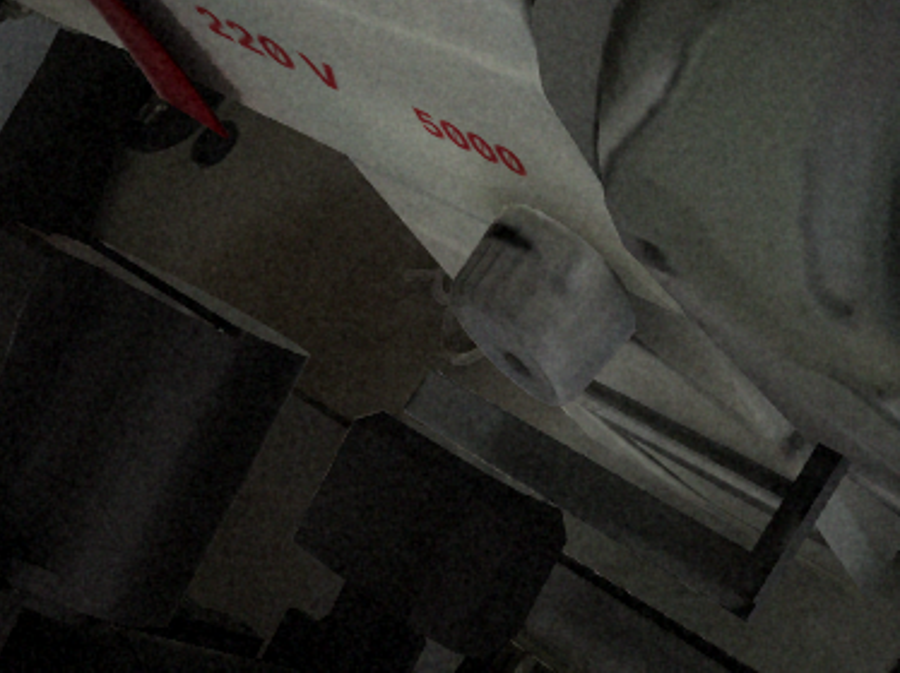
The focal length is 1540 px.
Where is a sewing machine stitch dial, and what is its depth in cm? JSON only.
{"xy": [530, 306], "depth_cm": 32.6}
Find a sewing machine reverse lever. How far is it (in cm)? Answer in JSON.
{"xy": [607, 508], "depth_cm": 38.7}
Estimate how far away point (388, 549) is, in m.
0.360
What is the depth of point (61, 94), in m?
0.788
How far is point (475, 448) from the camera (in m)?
0.417
